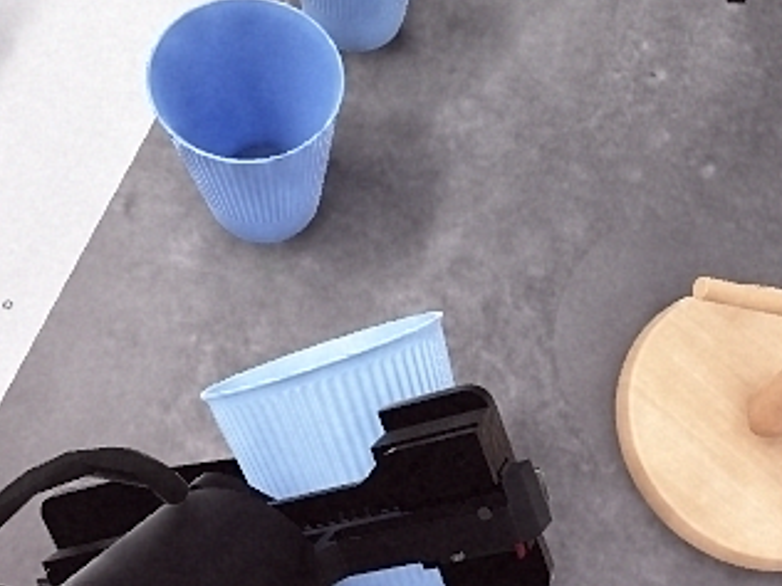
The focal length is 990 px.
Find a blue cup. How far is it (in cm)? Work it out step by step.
Pixel: (246, 105)
Edges: (200, 3), (318, 205)
Span in the image = √((318 − 200)² + (205 − 3)²) = 234 px
Real span ≈ 11.2 cm
Depth = focal length × real span / span in the image = 990 × 11.2 / 234 = 47.4 cm
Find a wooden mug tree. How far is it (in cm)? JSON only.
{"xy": [763, 399], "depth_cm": 49.8}
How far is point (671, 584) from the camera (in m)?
0.50
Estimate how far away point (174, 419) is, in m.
0.49
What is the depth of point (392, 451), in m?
0.25
